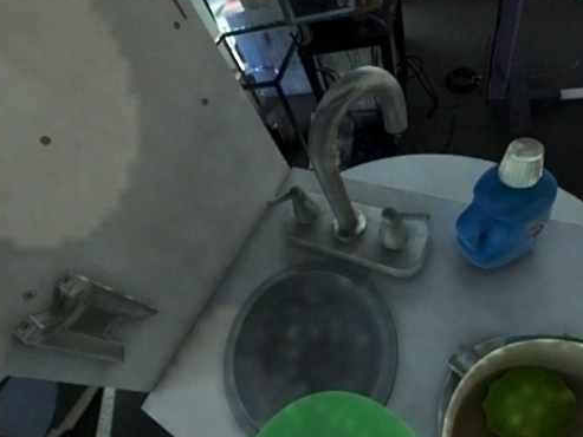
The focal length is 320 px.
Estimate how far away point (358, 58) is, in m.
1.64
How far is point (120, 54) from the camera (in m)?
0.22
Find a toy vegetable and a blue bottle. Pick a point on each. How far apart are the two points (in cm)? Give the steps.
Toy vegetable: at (526, 419), depth ~ 17.3 cm
Blue bottle: at (483, 235), depth ~ 25.0 cm
Offset across the image ~ 9.4 cm
Depth offset = 25.0 - 17.3 = 7.7 cm
Total distance = sqrt(offset across the image**2 + depth offset**2) = sqrt(9.4**2 + 7.7**2) = 12.2 cm
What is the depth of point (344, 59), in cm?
166.6
